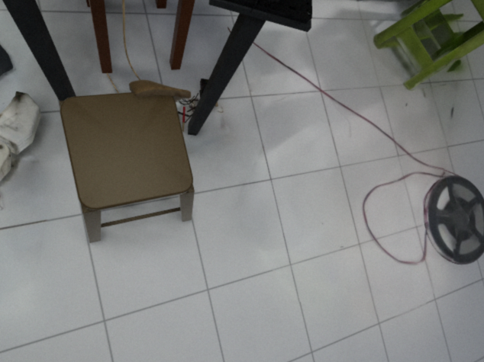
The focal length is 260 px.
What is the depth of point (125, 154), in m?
0.623
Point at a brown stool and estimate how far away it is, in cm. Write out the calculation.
Position in the image: (98, 135)
Endpoints: (72, 170), (185, 146)
Size in pixels = √((185 - 72)² + (170 - 146)²) = 116 px
Physical size ≈ 26.6 cm
Depth = focal length × physical size / size in pixels = 260 × 26.6 / 116 = 59.6 cm
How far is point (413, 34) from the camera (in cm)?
137.9
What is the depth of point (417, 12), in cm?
130.6
